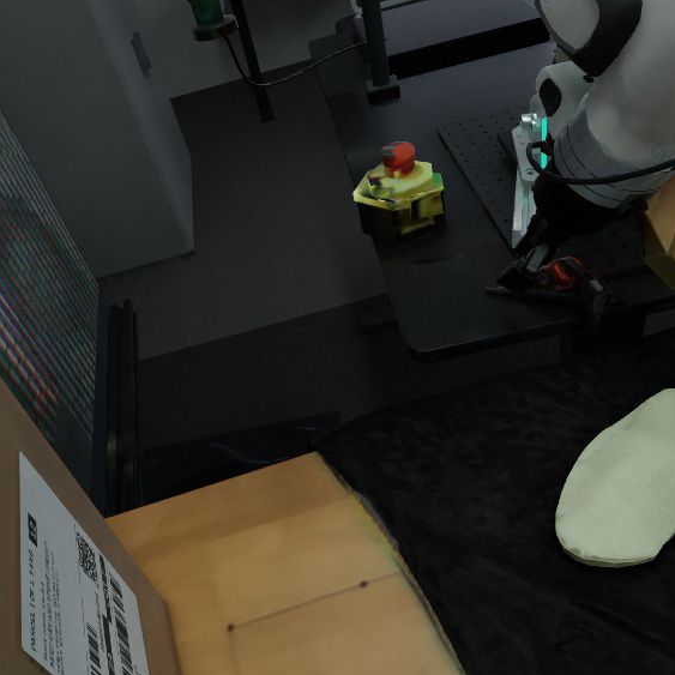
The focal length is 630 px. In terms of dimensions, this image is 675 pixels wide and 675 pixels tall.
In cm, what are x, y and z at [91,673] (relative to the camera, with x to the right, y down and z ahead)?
(-11.1, 15.2, 28.2)

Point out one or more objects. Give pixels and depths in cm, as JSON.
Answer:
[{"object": "emergency stop button", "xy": [389, 211], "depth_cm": 81.3}]

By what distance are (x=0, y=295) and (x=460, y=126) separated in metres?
1.03

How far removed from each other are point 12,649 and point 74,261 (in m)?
1.97

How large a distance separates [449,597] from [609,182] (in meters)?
0.31

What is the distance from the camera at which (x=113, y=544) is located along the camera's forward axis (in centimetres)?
40.3

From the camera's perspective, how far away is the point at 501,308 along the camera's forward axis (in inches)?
27.93

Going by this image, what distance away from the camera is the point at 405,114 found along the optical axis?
1.14 metres

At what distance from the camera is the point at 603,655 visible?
0.41 metres

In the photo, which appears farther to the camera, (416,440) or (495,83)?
(495,83)

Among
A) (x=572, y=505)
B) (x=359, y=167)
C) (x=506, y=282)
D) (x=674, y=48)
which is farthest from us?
(x=359, y=167)

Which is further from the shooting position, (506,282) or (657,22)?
(506,282)

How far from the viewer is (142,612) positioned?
1.341 ft

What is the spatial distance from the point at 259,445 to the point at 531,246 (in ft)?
4.17

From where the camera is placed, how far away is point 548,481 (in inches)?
19.94

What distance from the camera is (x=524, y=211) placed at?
782 mm

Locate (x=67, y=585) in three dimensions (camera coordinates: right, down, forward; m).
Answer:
(-0.128, 0.117, 0.294)

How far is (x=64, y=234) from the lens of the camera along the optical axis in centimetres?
199.4
